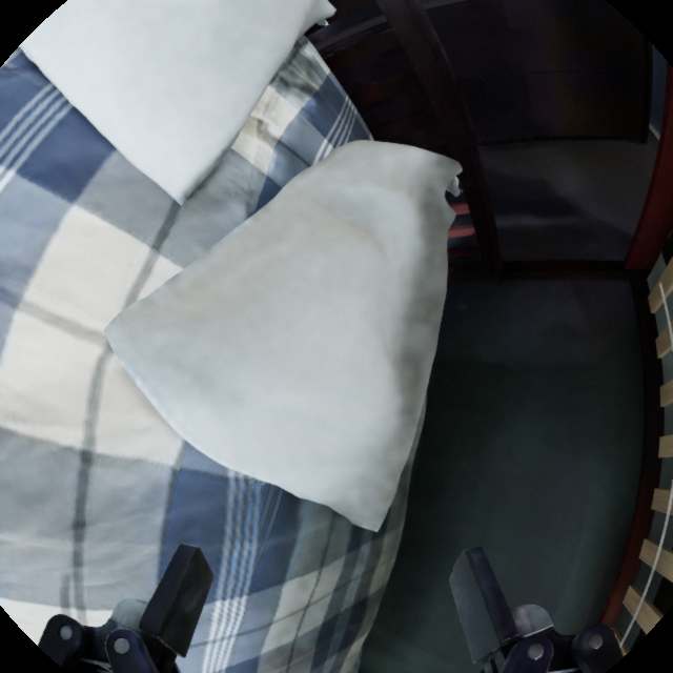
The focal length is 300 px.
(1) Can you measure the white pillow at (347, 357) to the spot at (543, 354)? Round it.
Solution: The white pillow at (347, 357) and the spot at (543, 354) sit about 94 centimetres from each other.
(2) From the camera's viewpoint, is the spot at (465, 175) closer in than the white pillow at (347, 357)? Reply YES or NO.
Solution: NO.
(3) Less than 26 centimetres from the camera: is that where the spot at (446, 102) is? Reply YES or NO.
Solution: NO.
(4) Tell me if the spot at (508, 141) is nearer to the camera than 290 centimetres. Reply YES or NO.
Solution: YES.
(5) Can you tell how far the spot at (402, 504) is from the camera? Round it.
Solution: Measured from the camera, the spot at (402, 504) is 59 centimetres away.
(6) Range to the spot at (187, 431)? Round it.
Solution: The distance from the camera to the spot at (187, 431) is 13 centimetres.
